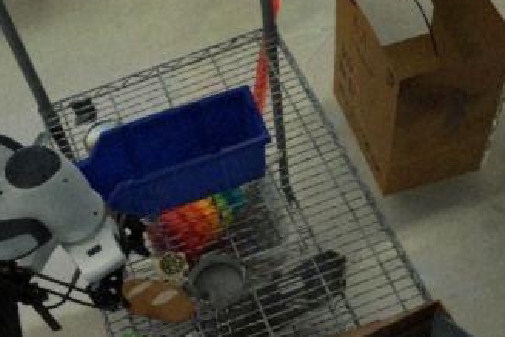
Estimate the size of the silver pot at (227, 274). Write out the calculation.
Actual span: about 9.9 cm
Edge pixels: (187, 280), (244, 280)
Apparent span = 244 - 187 = 57 px
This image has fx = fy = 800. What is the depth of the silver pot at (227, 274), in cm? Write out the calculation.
Distance = focal length * actual span / apparent span = 800 * 9.9 / 57 = 138.9 cm
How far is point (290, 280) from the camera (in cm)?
191.3
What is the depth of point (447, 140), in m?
2.116
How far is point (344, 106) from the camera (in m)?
2.422
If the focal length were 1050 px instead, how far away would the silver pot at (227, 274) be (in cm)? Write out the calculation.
Distance = focal length * actual span / apparent span = 1050 * 9.9 / 57 = 182.4 cm
